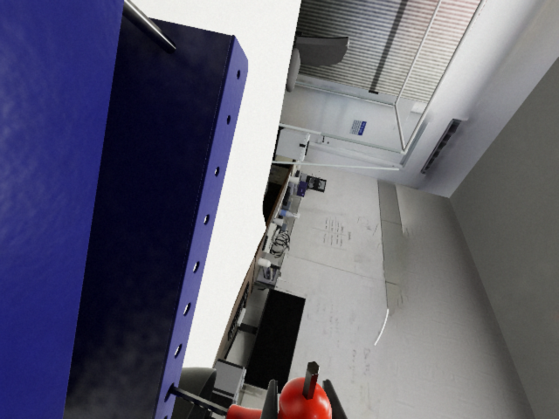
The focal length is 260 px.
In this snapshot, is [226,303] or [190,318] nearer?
[190,318]

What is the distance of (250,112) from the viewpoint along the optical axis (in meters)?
0.405

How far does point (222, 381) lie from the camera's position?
1601 millimetres

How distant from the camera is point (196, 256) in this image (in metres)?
0.110

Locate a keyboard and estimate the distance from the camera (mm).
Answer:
(230,332), 1870 mm

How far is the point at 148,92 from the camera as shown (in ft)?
0.313

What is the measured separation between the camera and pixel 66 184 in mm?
42

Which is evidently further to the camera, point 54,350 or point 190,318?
point 190,318

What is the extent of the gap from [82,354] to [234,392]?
1795 millimetres

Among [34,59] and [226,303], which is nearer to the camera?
[34,59]

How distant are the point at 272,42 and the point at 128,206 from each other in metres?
0.413

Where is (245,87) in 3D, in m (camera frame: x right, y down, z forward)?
(-0.046, -0.168, 0.356)

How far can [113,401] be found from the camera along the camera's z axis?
11.5 cm

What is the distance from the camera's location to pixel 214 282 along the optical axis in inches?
18.53

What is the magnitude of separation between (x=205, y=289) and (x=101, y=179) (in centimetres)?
36.1

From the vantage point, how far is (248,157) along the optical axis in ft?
1.535

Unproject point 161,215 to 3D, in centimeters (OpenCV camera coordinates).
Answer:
(-4.6, 0.2, 10.1)

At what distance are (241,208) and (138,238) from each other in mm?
418
